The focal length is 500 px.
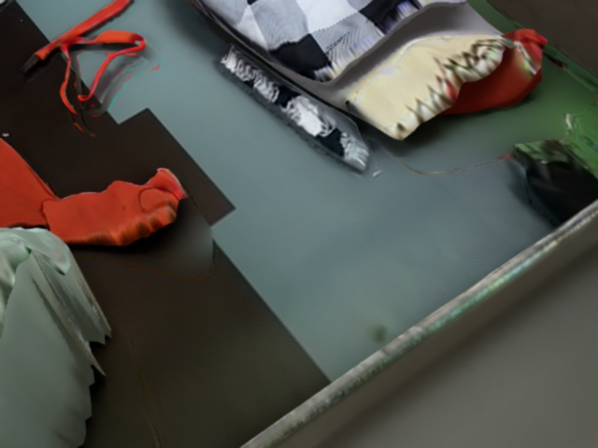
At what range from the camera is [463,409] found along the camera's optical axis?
0.721 ft

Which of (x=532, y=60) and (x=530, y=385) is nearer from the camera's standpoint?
(x=530, y=385)

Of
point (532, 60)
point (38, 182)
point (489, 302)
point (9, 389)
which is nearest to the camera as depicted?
point (9, 389)

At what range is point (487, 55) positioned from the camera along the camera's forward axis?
0.917 feet

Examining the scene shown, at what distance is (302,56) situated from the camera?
287 mm

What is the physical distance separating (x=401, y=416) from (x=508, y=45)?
0.713 ft

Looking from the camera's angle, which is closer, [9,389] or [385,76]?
[9,389]

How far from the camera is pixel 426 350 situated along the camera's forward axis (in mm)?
205

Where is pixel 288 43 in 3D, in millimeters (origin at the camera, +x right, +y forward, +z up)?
(-6, 290, 106)

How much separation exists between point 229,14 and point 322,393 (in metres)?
0.231

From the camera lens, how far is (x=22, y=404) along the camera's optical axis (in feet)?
0.567

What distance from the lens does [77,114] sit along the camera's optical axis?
0.287 meters

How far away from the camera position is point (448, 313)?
0.196 m

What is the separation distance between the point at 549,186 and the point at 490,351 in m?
0.101

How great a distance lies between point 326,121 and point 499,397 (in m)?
0.169

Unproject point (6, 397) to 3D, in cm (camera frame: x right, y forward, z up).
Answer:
(-9.7, 16.5, -5.7)

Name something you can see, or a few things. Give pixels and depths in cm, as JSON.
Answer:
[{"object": "orange fabric strip", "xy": [120, 4], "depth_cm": 33.7}, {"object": "patterned fabric strip", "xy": [243, 69], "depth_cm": 30.8}]

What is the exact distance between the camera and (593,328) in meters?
0.237
